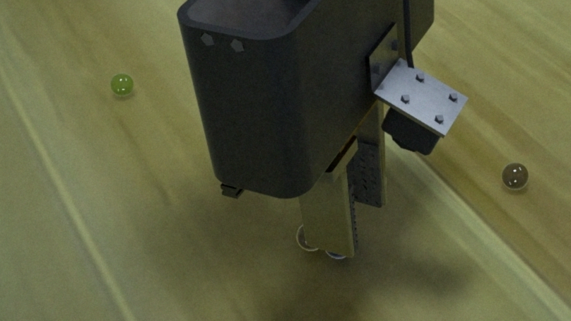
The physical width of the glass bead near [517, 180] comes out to 0.014m.
